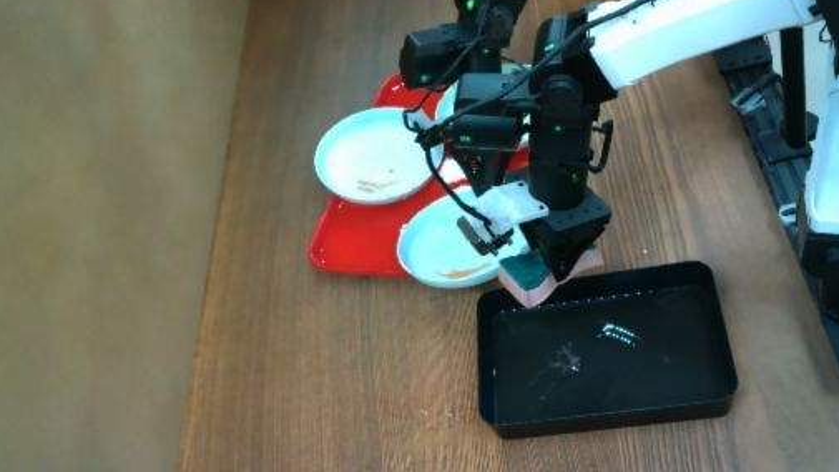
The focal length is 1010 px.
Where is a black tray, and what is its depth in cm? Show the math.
Pixel: (657, 316)
Edge pixels: (477, 363), (727, 336)
Apparent span = √((727 - 477)² + (363 - 336)²) = 251 px
True span ≈ 27.0 cm
Depth = focal length · true span / apparent span = 1010 · 27.0 / 251 = 108.6 cm
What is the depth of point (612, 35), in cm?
83.4
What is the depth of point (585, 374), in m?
1.106
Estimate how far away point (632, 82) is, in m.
0.859
